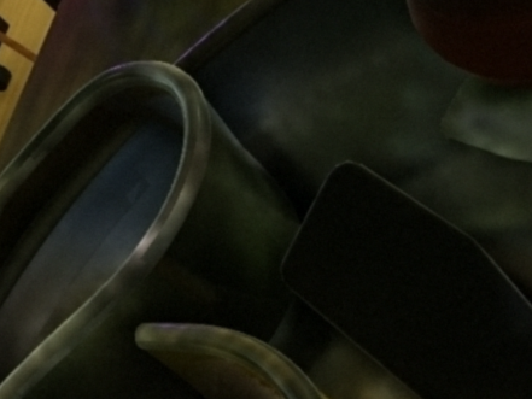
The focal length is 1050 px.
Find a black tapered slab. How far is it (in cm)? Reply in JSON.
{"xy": [427, 298], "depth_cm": 20.0}
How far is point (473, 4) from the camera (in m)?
0.122
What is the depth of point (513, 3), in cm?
11.9
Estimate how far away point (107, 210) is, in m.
0.253
